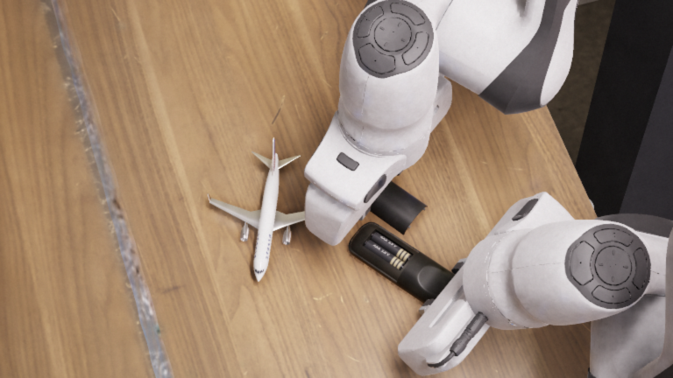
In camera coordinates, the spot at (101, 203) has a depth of 1.5 m.
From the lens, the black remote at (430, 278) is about 1.4 m away.
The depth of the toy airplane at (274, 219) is 1.4 m.
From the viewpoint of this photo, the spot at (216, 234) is 1.5 m away.
